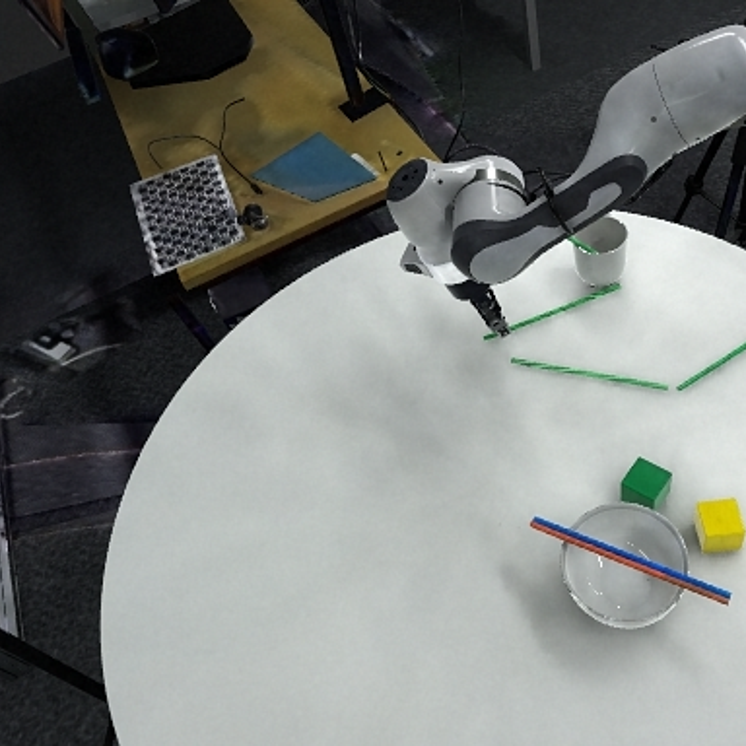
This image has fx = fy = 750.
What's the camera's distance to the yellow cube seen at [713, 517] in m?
0.956 m
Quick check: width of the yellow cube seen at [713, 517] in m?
0.059 m
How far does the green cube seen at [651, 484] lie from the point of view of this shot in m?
1.000 m
